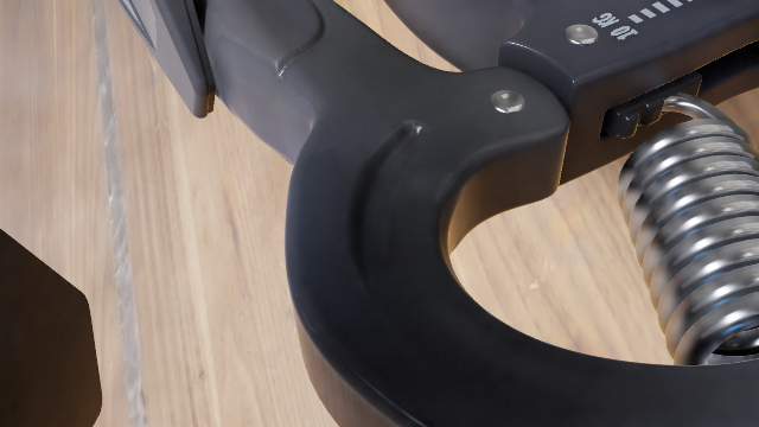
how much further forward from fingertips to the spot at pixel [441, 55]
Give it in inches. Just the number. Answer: 2.8
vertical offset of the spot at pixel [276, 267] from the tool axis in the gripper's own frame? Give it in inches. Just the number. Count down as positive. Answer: 5.2
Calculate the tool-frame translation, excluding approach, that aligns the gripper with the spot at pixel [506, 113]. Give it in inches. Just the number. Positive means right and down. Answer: 0.2, -0.5
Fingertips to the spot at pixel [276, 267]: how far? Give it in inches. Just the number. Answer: 13.4
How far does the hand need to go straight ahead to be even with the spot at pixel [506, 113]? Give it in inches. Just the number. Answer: 1.3
